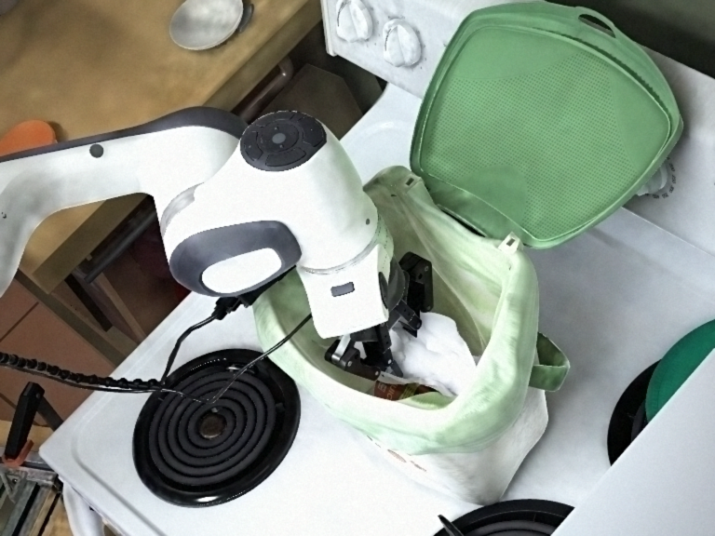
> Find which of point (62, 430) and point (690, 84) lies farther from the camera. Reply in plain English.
That would be point (62, 430).
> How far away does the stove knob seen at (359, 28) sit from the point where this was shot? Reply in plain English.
It's roughly 1.94 m from the lens.
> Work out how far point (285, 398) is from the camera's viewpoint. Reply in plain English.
Depth: 1.91 m.
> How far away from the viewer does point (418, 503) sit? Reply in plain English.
1.78 m from the camera.
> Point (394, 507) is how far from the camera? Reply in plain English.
Roughly 1.79 m.
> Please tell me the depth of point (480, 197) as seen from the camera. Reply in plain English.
Estimated at 1.69 m.
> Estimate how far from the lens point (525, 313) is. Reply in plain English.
Approximately 1.60 m.
